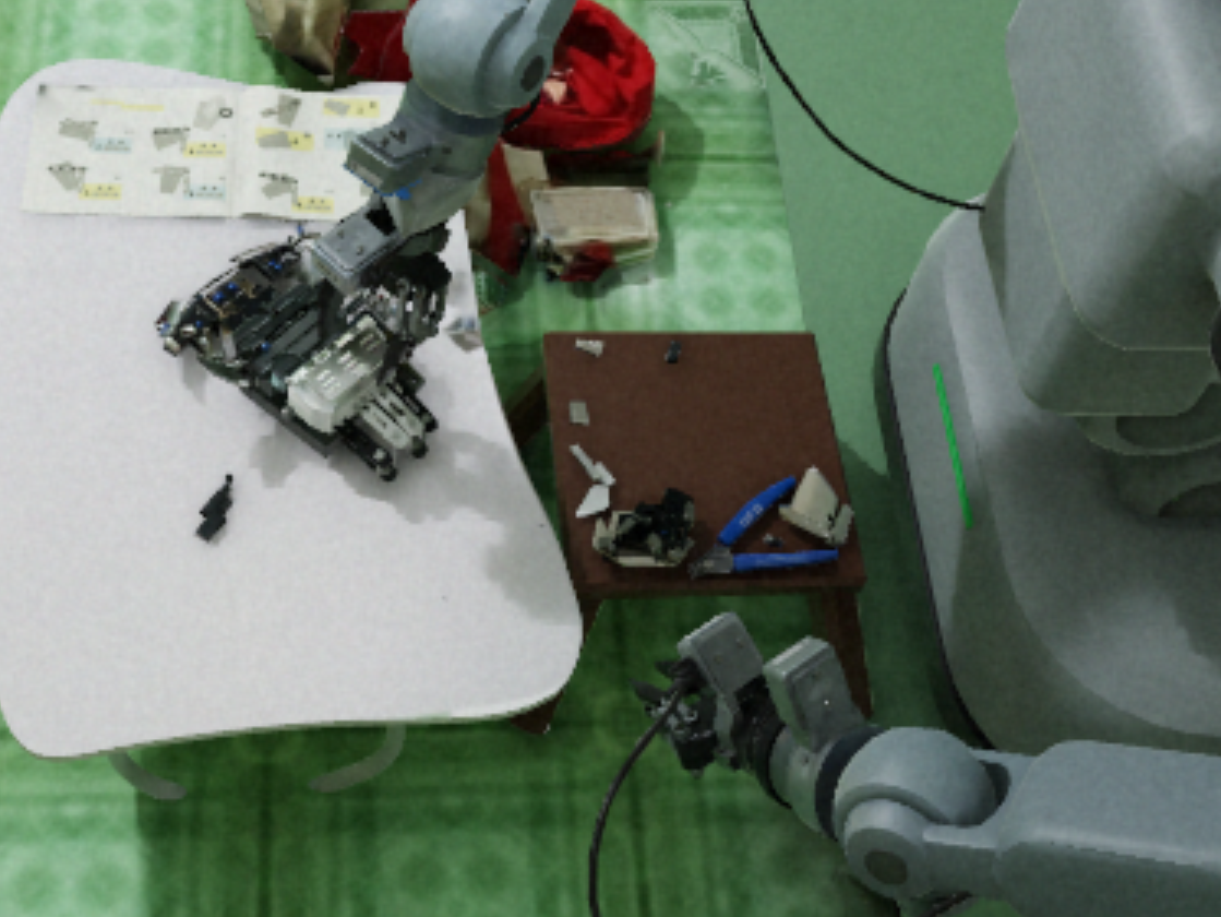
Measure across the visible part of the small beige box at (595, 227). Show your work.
Actual span ≈ 13.1 cm
Endpoints: (530, 227), (657, 227)
Apparent span = 657 - 530 = 127 px
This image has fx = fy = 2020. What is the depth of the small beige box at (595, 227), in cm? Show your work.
Depth = focal length × actual span / apparent span = 2020 × 13.1 / 127 = 208.4 cm
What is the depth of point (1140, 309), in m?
1.310
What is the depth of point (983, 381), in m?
1.742
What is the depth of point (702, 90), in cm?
222.2
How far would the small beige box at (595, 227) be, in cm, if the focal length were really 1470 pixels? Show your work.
Depth = focal length × actual span / apparent span = 1470 × 13.1 / 127 = 151.6 cm
